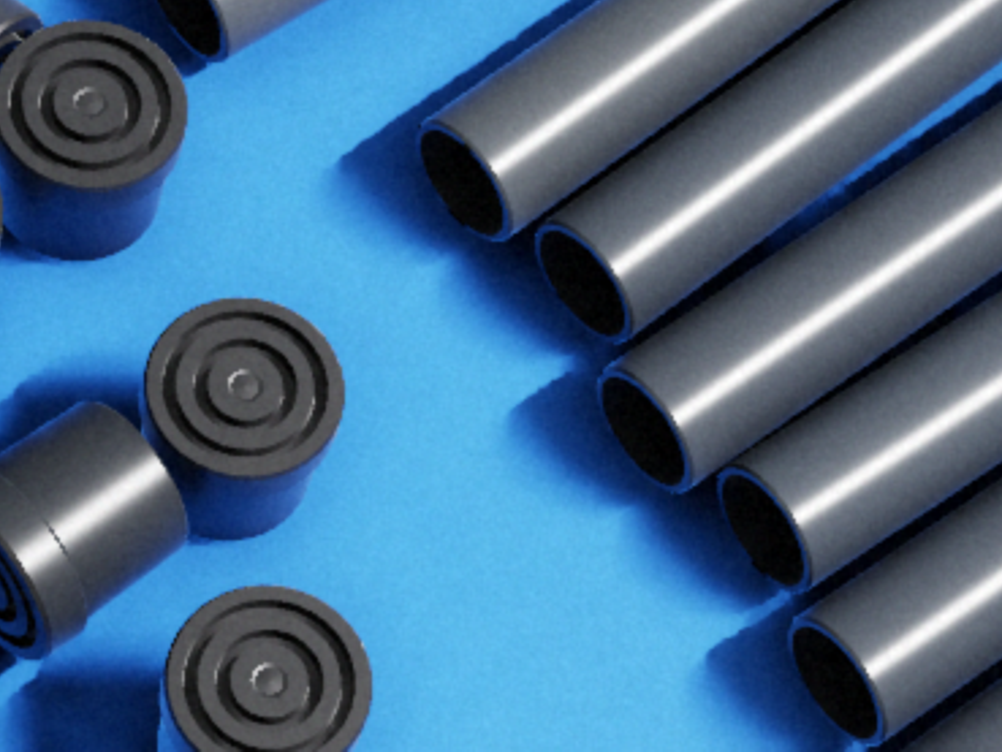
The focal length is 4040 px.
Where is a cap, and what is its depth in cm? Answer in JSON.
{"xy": [33, 514], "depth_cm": 63.4}
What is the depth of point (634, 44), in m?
0.708
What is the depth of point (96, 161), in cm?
66.8
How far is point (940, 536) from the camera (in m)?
0.678
